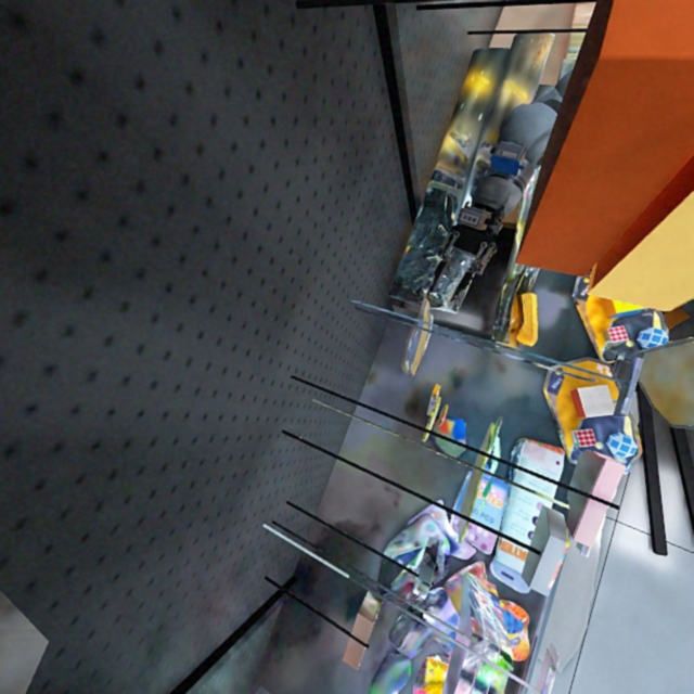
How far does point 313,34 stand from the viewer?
0.309 metres

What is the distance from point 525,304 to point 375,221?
0.362m

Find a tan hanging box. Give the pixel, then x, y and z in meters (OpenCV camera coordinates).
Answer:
[365, 621], at (0.031, 0.456, 0.553)

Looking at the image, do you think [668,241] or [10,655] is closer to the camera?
[10,655]

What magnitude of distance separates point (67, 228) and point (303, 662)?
3.116 feet

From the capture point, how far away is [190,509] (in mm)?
360

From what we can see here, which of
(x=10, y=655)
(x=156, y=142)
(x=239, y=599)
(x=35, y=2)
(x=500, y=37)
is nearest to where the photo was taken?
(x=10, y=655)

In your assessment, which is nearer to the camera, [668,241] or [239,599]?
[668,241]

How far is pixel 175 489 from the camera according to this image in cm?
32.9

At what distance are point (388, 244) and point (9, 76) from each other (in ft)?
1.926

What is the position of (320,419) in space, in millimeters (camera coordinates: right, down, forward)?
(-50, 137, 633)

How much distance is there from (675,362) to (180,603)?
30.36 inches

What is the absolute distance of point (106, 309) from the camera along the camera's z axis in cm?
21.7

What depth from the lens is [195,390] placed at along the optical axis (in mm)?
313

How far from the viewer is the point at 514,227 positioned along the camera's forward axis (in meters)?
0.772

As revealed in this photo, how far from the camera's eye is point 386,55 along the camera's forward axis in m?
0.426

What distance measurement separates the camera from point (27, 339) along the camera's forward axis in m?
0.184

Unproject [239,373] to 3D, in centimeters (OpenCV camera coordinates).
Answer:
(-11.8, 2.9, 36.4)
